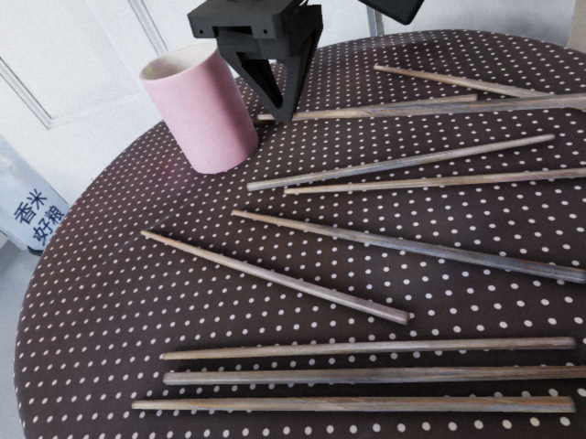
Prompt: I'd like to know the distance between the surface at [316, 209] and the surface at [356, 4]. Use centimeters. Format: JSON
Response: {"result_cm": 46.3}

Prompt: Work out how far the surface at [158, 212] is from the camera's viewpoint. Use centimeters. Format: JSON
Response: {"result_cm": 37.7}

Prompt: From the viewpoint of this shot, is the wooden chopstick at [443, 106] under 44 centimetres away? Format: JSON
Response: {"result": true}

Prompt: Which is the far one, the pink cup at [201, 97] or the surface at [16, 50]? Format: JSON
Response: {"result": "surface at [16, 50]"}

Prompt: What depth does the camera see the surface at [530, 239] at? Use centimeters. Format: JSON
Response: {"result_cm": 23.6}

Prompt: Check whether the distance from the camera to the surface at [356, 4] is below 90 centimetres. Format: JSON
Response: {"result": true}

